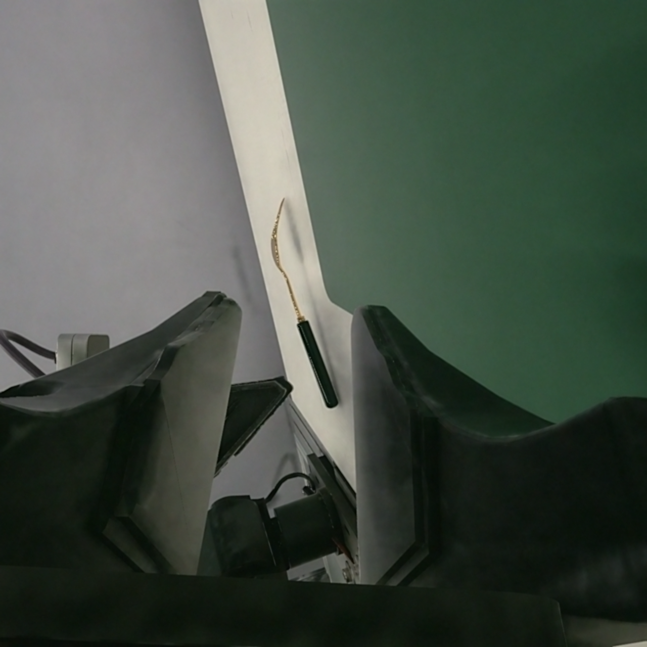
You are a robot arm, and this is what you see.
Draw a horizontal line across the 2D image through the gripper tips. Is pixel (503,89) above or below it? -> above
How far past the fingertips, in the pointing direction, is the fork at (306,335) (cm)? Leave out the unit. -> 18.7
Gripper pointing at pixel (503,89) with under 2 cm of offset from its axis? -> no
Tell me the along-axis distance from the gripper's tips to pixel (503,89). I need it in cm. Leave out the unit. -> 7.1
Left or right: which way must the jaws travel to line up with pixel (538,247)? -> right
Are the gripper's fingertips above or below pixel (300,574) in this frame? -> above
